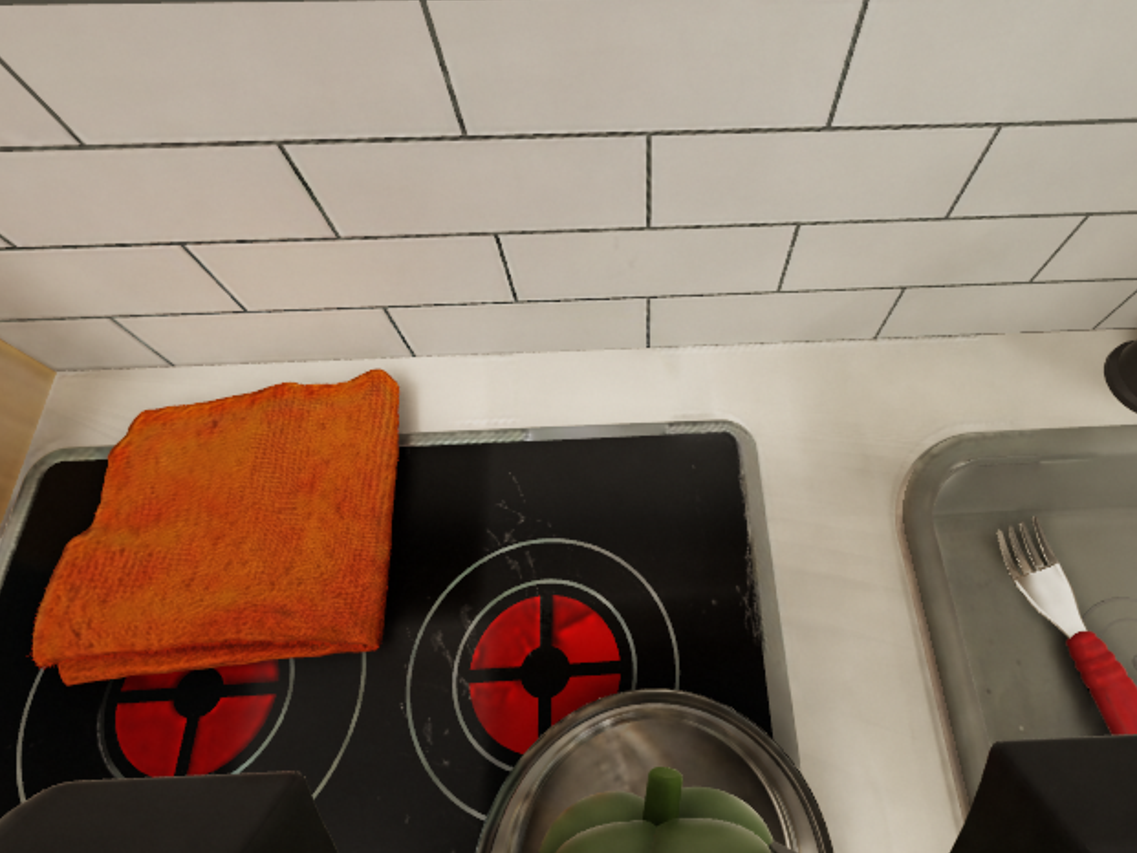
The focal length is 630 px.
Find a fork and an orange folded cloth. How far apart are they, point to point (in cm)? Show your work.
Fork: at (1128, 714), depth: about 26.4 cm
Orange folded cloth: at (226, 559), depth: about 22.0 cm
Difference across the image: about 35.3 cm
Depth difference = 26.4 - 22.0 = 4.4 cm
Distance = sqrt(difference across the image^2 + depth difference^2) = sqrt(35.3^2 + 4.4^2) = 35.6 cm
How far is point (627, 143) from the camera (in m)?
0.18
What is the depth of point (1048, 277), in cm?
24.5
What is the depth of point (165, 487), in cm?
23.1
